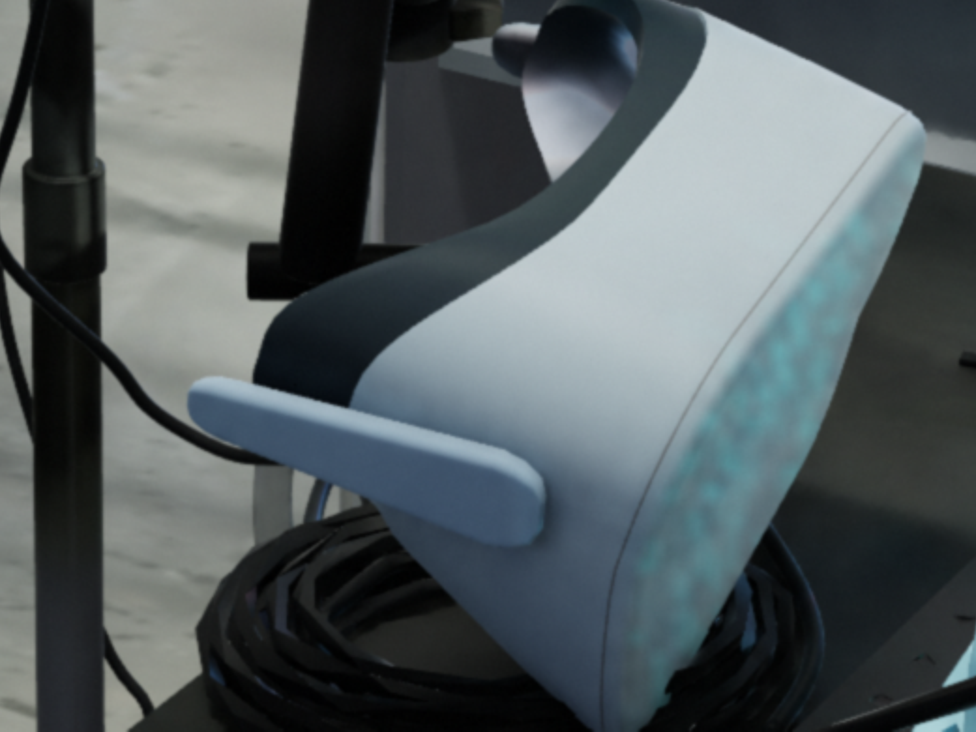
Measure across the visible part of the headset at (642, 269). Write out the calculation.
Real span: about 17.3 cm
Endpoints: (416, 561), (805, 60)
Span in pixels = sqrt((805 - 416)^2 + (561 - 60)^2) = 634 px
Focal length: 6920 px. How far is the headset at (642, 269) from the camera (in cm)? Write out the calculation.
Depth = focal length * real span / span in pixels = 6920 * 17.3 / 634 = 188.8 cm
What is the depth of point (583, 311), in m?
1.731
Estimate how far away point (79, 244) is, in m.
2.164
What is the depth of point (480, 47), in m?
2.456
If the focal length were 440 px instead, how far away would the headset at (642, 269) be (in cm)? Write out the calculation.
Depth = focal length * real span / span in pixels = 440 * 17.3 / 634 = 12.0 cm
